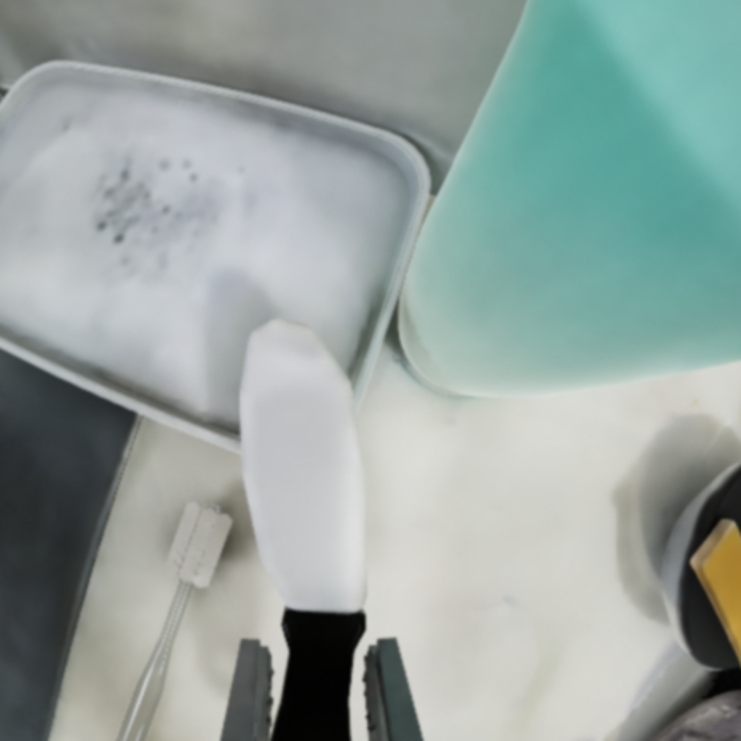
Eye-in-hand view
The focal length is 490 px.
Prompt: Is it an upward or downward move in the gripper's image to point at the toothbrush?
Response: Down

Prompt: Say whether the black round disc is left of the gripper. True or false?
Response: False

Prompt: how far till the fingertips are even with the toothbrush
Response: 2.5 centimetres

